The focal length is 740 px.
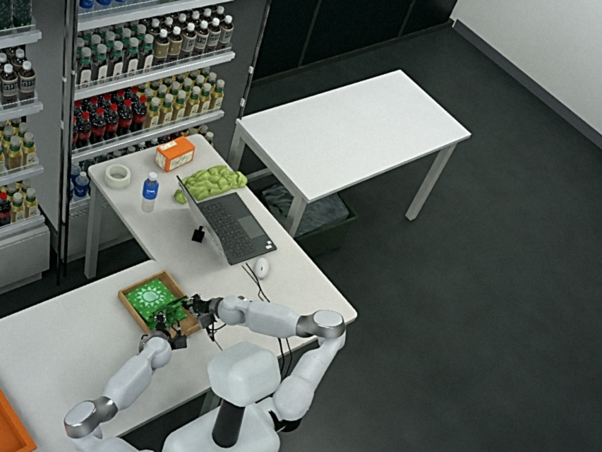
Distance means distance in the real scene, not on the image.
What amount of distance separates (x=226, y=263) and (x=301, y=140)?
3.013ft

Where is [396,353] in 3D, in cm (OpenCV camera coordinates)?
(50.4, 67.4, 391.1)

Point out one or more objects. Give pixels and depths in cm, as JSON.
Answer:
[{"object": "clear water bottle", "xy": [149, 203], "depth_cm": 305.8}, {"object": "wooden container", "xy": [139, 320], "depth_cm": 271.7}, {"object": "green cloth", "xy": [222, 178], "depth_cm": 329.0}, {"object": "white furniture", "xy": [340, 143], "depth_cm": 374.7}, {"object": "black laptop", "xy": [238, 231], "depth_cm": 315.4}]

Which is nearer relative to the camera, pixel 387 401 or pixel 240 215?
pixel 240 215

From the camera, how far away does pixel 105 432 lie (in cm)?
243.5

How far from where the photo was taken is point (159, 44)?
313.9 centimetres

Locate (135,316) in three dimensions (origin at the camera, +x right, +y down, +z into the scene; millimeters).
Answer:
(-616, 337, 2733)

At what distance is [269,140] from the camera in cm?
362.2

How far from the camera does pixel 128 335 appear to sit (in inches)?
106.27

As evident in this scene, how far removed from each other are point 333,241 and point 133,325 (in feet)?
5.567

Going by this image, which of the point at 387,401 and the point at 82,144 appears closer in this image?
the point at 82,144

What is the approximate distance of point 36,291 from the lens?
3587 millimetres

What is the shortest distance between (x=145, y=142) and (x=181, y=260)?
0.937 m

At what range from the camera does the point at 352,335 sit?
391.2 centimetres

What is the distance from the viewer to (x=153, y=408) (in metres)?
2.535

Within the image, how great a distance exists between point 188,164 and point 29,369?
4.004 ft

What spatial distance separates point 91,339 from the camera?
2648mm
